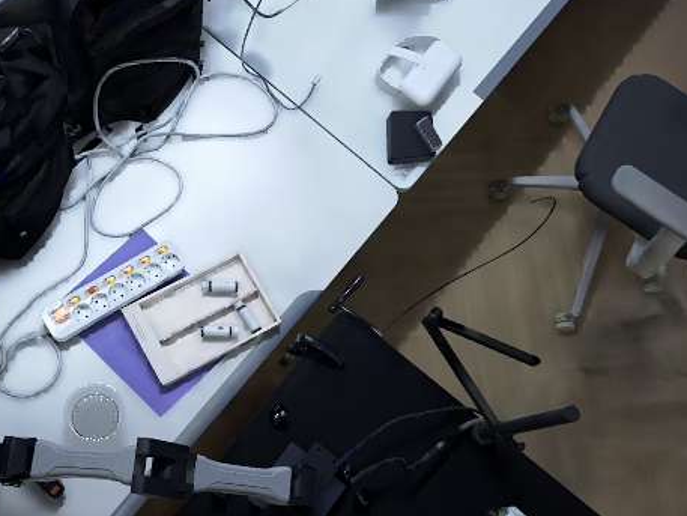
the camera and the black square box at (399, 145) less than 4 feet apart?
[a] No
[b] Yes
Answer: [a] No
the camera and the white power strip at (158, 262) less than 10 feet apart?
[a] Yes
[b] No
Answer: [a] Yes
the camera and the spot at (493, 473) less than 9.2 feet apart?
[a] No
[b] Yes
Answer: [b] Yes
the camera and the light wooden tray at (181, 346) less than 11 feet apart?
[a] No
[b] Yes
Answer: [b] Yes
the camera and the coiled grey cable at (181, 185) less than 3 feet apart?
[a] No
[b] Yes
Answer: [a] No
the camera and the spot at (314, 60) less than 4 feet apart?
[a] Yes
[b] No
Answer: [b] No
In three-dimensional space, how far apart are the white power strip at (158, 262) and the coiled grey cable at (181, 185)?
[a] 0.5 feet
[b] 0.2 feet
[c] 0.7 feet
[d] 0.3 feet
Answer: [c] 0.7 feet
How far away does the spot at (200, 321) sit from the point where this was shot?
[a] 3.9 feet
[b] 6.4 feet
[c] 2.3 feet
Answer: [b] 6.4 feet
